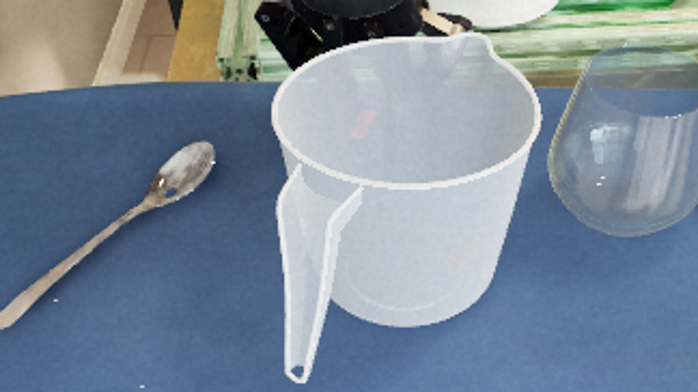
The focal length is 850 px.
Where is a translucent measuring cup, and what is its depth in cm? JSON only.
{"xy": [429, 212], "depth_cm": 40.0}
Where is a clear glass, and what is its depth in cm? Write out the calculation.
Location: (608, 175)
Edge pixels: (611, 234), (658, 45)
Apparent size = √((658 − 611)² + (234 − 45)²) = 195 px
True size ≈ 11.4 cm
Depth = focal length × true size / apparent size = 850 × 11.4 / 195 = 49.7 cm
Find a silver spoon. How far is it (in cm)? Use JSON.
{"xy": [182, 166], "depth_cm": 56.8}
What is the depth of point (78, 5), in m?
1.887
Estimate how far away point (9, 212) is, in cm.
54.6
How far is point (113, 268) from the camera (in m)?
0.510
